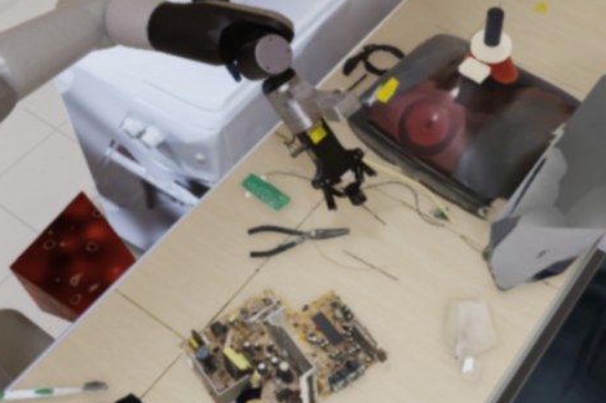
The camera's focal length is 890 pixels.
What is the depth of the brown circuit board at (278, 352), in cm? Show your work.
Physical size ≈ 25.5 cm
Edge pixels: (210, 396), (350, 308)
Size in the image = sqrt((350 - 210)^2 + (396 - 308)^2) = 165 px
Depth = focal length * physical size / size in the image = 890 * 25.5 / 165 = 137.5 cm
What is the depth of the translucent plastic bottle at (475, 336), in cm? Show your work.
Physical size ≈ 7.8 cm
Edge pixels: (445, 336), (496, 336)
Size in the image = 496 - 445 = 51 px
Depth = focal length * physical size / size in the image = 890 * 7.8 / 51 = 136.1 cm
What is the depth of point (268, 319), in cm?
133.4
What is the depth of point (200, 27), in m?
1.297
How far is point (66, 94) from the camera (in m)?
2.065
